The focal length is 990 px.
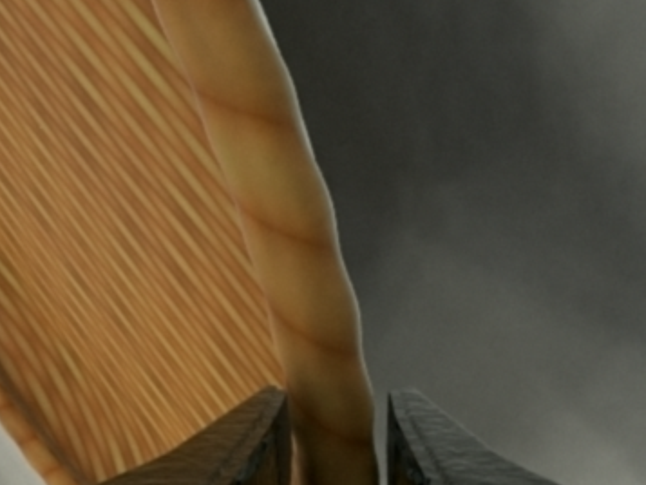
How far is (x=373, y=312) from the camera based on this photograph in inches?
6.27

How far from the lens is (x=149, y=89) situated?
4.93 inches

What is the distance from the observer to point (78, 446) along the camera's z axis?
208 mm

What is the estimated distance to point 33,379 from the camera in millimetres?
216

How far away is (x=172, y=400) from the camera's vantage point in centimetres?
17.2

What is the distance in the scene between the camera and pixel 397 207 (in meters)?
0.139

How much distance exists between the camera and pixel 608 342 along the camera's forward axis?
11.8cm

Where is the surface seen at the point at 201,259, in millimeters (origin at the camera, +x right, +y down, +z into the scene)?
(-17, 2, 136)

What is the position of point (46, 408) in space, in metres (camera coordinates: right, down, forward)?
(-0.060, 0.036, 0.214)

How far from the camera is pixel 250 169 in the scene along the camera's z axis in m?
0.081

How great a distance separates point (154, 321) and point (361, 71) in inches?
2.23

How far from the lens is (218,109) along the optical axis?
8.1cm

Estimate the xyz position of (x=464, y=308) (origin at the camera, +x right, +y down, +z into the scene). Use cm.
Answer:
(2.0, 0.9, 13.9)

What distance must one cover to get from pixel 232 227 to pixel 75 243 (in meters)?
0.060
